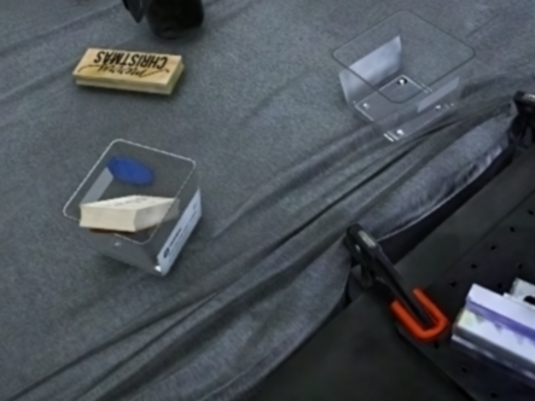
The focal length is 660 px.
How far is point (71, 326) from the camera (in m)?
0.628
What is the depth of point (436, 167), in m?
0.613
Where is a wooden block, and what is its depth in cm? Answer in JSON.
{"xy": [146, 68], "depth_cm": 81.9}
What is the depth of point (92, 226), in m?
0.560
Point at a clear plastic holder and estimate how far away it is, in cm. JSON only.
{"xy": [358, 71], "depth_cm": 70.8}
